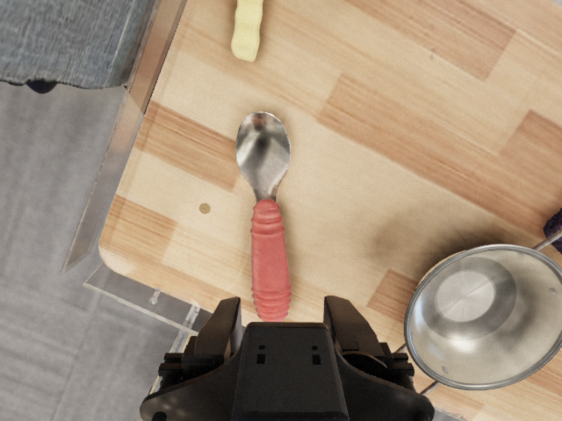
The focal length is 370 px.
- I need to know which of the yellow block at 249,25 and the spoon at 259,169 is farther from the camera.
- The spoon.
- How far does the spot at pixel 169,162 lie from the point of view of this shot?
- The camera is 22.1 cm from the spot at pixel 169,162.
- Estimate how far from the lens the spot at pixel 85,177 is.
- 83.6 cm, roughly.
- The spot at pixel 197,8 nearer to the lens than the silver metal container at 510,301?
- yes
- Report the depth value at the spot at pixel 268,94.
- I'd estimate 21.0 cm.
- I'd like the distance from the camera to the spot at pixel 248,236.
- It's 23.4 cm away.
